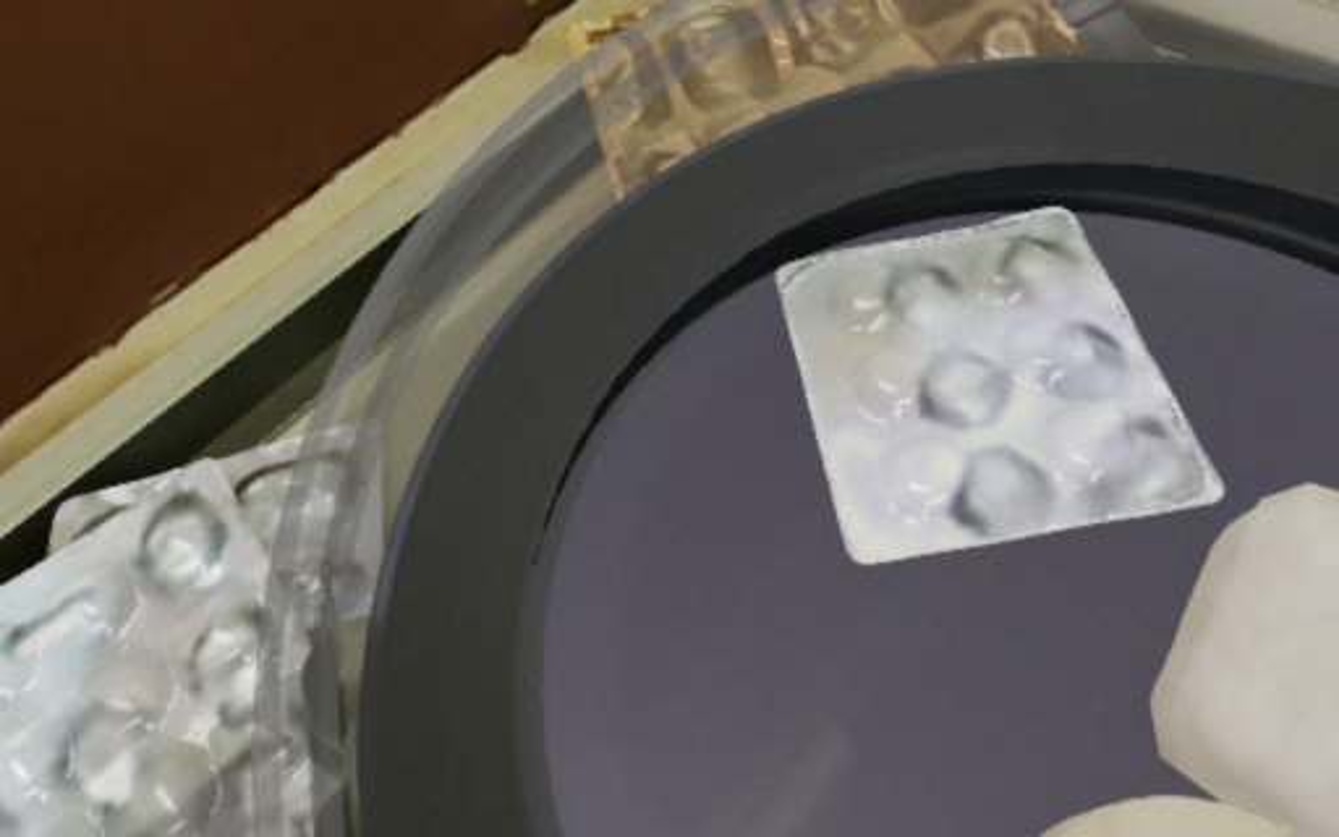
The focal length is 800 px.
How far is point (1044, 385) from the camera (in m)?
0.135
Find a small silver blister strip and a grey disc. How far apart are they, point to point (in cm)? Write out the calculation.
Small silver blister strip: pixel (976, 349), depth ~ 14.2 cm
Grey disc: pixel (1220, 200), depth ~ 15.0 cm
Gap across the image ~ 5.7 cm
Depth gap = 15.0 - 14.2 = 0.8 cm
Distance = sqrt(gap across the image**2 + depth gap**2) = sqrt(5.7**2 + 0.8**2) = 5.8 cm
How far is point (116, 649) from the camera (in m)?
0.136
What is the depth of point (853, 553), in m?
0.126
